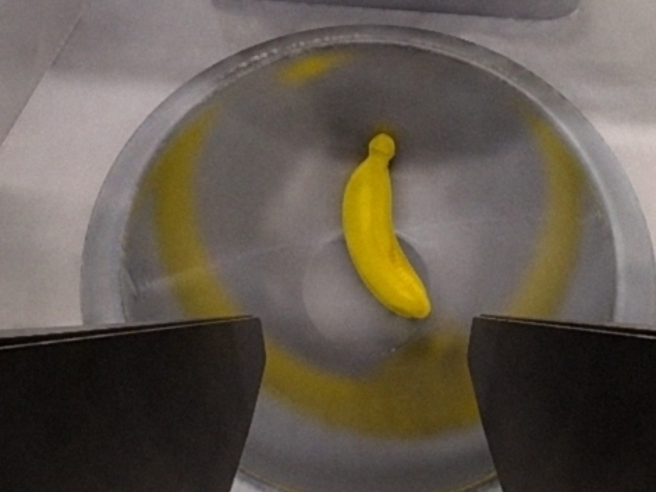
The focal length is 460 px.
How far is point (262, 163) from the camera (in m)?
0.181
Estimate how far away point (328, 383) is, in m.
0.159
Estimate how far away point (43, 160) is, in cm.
14.2
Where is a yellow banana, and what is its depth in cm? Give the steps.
Pixel: (372, 233)
Endpoints: (363, 163), (397, 313)
Apparent span = √((397 - 363)² + (313 - 163)²) = 154 px
Physical span ≈ 5.9 cm
Distance = focal length × physical span / apparent span = 460 × 5.9 / 154 = 17.6 cm
